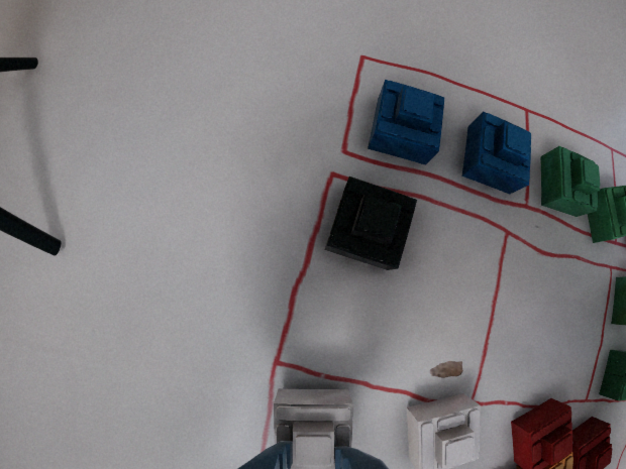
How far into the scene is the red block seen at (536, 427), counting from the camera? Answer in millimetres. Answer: Roughly 125 mm from the viewpoint.
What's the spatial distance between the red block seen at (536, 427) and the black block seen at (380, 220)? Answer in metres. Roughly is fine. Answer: I'd say 0.14 m.
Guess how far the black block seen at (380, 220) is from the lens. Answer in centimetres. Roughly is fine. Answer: I'd say 13 cm.
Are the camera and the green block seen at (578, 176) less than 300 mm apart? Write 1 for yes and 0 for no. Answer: 1
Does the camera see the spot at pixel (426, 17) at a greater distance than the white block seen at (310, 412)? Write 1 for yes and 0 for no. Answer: 1
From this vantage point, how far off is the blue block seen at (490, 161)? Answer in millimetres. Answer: Looks like 140 mm.
